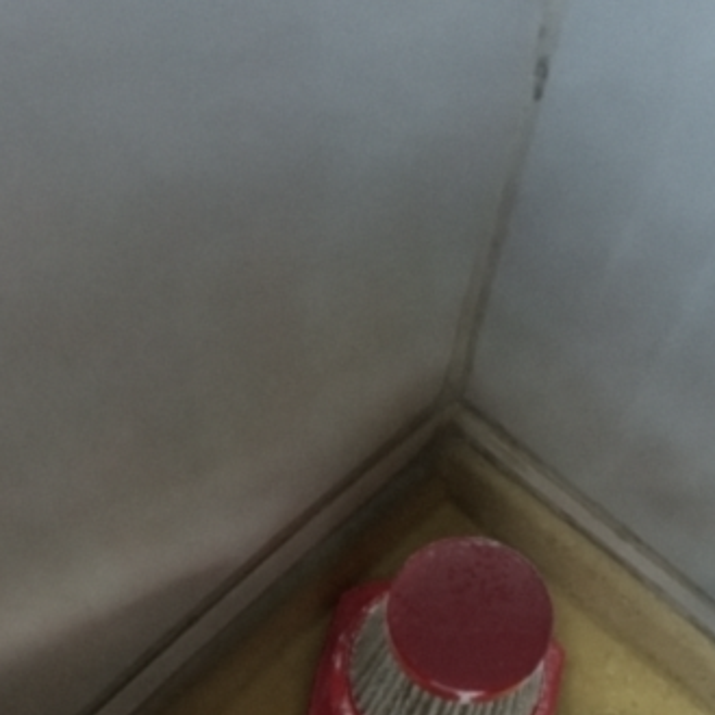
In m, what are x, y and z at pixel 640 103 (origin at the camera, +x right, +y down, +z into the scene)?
(0.072, -0.072, 0.167)

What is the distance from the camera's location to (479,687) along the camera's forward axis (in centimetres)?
15.9

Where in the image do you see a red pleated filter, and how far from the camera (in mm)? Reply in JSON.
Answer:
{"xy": [479, 674], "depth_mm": 162}

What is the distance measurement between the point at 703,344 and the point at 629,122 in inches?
2.74

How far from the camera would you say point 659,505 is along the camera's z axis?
9.27 inches

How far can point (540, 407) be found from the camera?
0.26 m

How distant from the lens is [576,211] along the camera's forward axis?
202 mm

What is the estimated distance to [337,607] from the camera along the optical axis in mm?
269

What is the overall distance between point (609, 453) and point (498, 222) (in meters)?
0.10

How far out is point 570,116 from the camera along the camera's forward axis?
0.612 feet

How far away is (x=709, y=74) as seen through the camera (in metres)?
0.15

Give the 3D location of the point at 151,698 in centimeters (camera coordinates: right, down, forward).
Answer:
(-8.1, 12.2, 22.7)

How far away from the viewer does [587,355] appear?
0.23m
